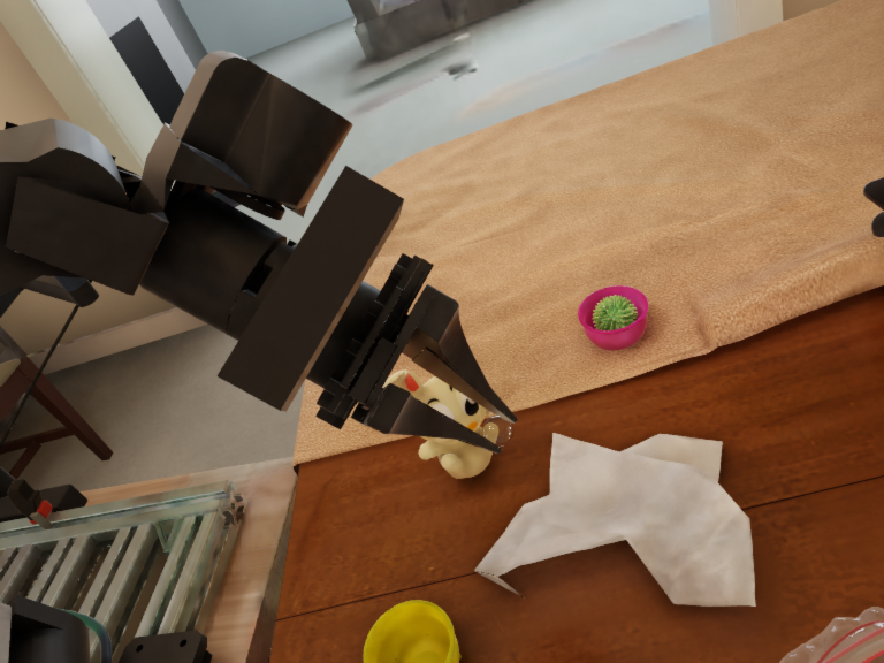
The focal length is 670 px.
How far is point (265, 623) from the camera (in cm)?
56.6
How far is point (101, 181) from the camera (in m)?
0.27
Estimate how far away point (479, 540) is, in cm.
49.3
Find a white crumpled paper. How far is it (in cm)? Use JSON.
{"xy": [645, 507], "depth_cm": 44.4}
